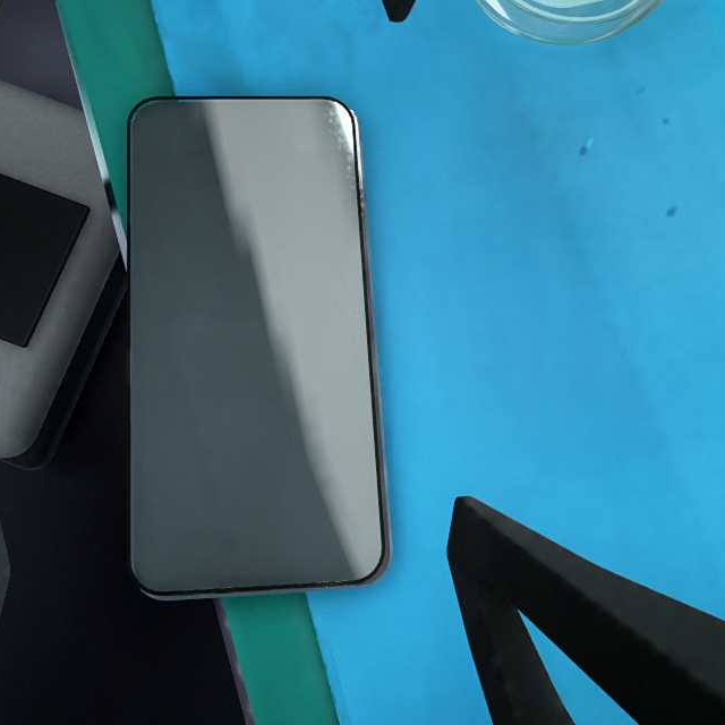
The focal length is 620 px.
In this image, is the dark grey phone @ (x=372, y=309) less than 5 cm from the tips of the fingers? True or false?
False
Shift the hand to face the surface at (x=644, y=154): how much over and up or down? Use a full sentence.
For a straight-on approach to the surface at (x=644, y=154), shift the end effector 14.2 cm right and 4.8 cm up.
Report the distance the screen protector @ (x=212, y=417) lies ahead of the fingertips along the gripper's heading. Use a full sentence.
Only counting the approach direction, the screen protector @ (x=212, y=417) is forward of the fingertip plane by 6.4 cm.
My camera shows the surface at (x=641, y=79); should I move up or down in this frame to point straight at it? Use a full sentence.
To face the surface at (x=641, y=79) head-on, the arm should shift in its camera frame up.
What advance is still needed to bring the fingertips level with the surface at (x=644, y=154)? Use a full sentence.
Ignoring sideways offset, the surface at (x=644, y=154) is ahead of the fingertips along the gripper's pointing direction by 12.5 cm.
Tell me the sideways offset of the screen protector @ (x=212, y=417) relative to the end effector. Use a full sentence.
Relative to the jaws, the side-to-side position of the screen protector @ (x=212, y=417) is 0.7 cm left.
Tell me the sideways offset of the surface at (x=641, y=79) relative to the end effector. Use a full sentence.
Lining my fingers up with the surface at (x=641, y=79) takes a sideways move of 14.6 cm right.
